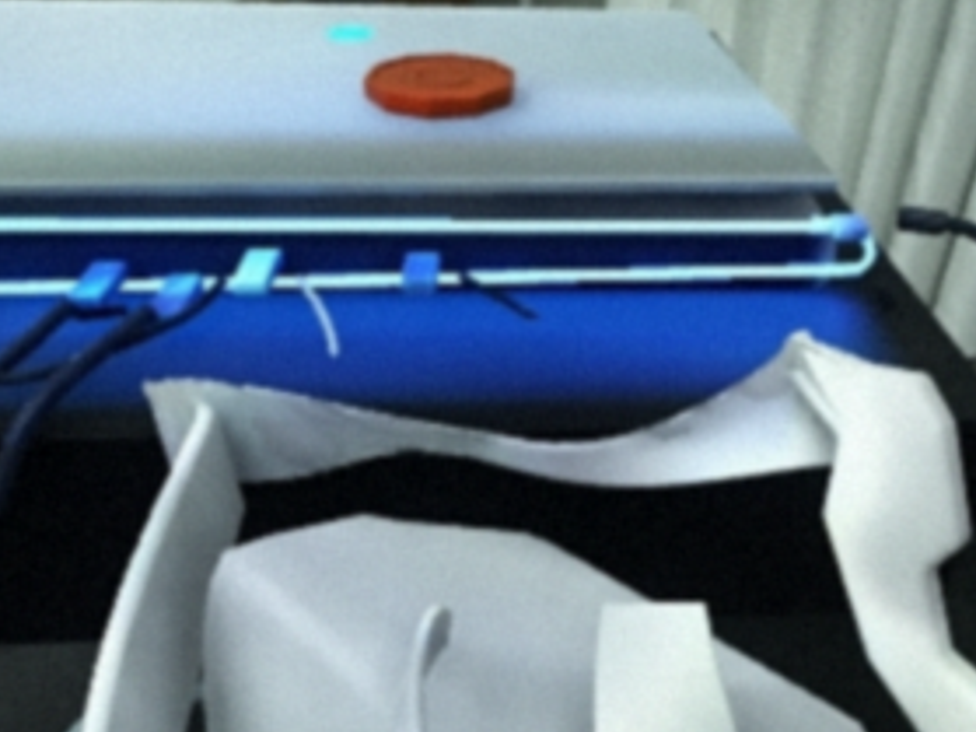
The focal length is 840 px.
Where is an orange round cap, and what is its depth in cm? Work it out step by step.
Location: (400, 92)
Opposite edges: (363, 85), (514, 85)
Size in the image = 514 - 363 = 151 px
Physical size ~ 6.1 cm
Distance from the camera = focal length * physical size / size in the image = 840 * 6.1 / 151 = 33.9 cm
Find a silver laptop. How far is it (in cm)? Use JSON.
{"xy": [138, 187], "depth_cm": 27.5}
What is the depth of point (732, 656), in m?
0.199
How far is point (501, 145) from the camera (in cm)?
31.6
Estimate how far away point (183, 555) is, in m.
0.199
